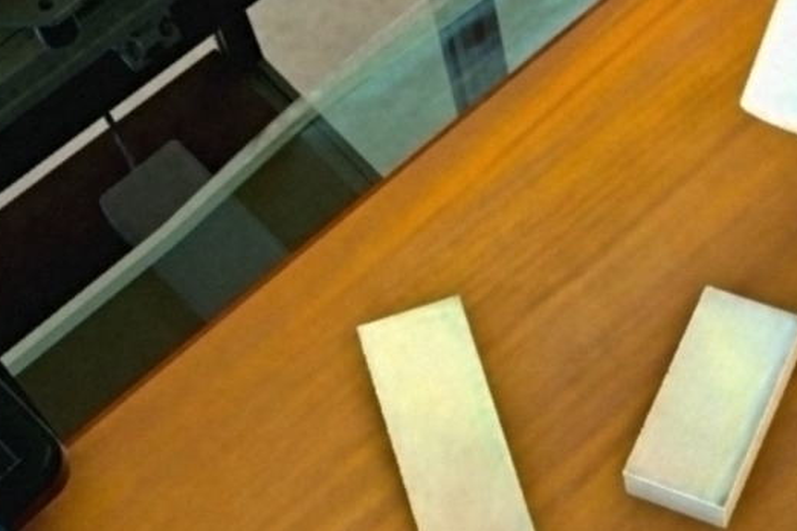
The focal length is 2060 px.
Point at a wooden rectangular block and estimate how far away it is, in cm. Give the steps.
Position in the image: (735, 362)
Edge pixels: (670, 509), (758, 302)
Size in pixels = √((758 − 670)² + (509 − 302)²) = 225 px
Actual size ≈ 6.3 cm
Depth = focal length × actual size ÷ size in pixels = 2060 × 6.3 ÷ 225 = 57.7 cm
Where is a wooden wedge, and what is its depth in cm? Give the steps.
Position in the image: (464, 496)
Edge pixels: (405, 486), (509, 453)
Size in pixels = √((509 − 405)² + (486 − 453)²) = 109 px
Actual size ≈ 3.0 cm
Depth = focal length × actual size ÷ size in pixels = 2060 × 3.0 ÷ 109 = 56.7 cm
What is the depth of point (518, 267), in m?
0.60
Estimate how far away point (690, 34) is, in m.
0.62
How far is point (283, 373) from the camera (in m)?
0.59
